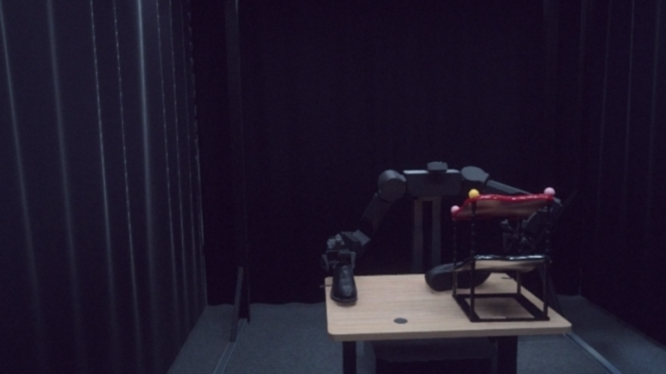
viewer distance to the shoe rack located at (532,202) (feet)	5
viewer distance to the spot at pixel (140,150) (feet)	7
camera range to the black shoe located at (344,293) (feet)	6
